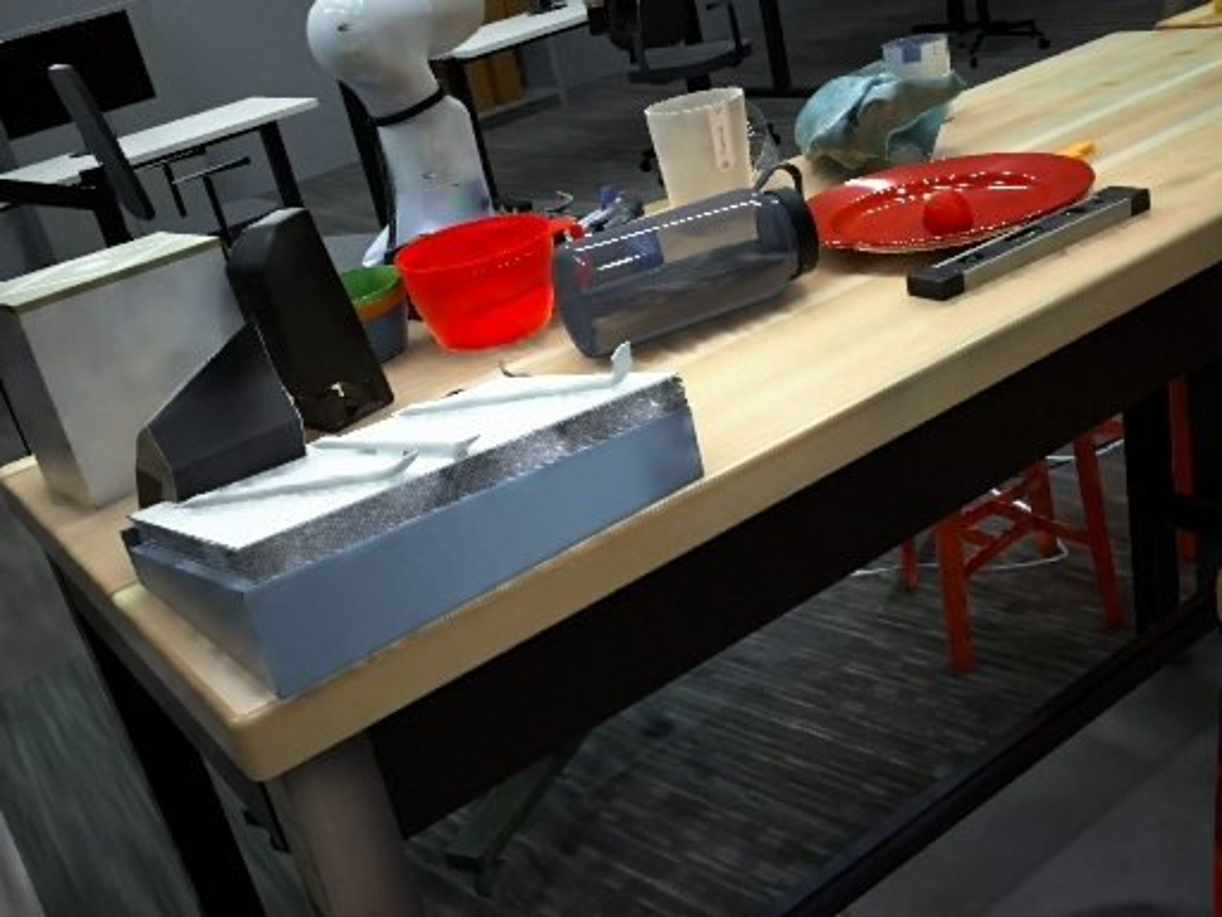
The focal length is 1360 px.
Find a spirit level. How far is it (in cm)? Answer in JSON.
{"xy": [1015, 242], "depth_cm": 103.6}
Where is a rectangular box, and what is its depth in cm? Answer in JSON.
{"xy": [309, 622], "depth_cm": 67.5}
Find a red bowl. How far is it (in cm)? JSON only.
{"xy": [459, 297], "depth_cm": 110.4}
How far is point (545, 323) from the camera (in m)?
1.160
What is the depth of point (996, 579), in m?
2.469
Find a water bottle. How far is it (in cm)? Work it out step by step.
Pixel: (753, 249)
Edge pixels: (559, 308), (795, 229)
Span in the image = sqrt((795 - 559)**2 + (308 - 229)**2) = 249 px
Actual span ~ 19.4 cm
Distance from the camera = focal length * actual span / span in the image = 1360 * 19.4 / 249 = 106.0 cm
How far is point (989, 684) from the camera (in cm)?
219.5
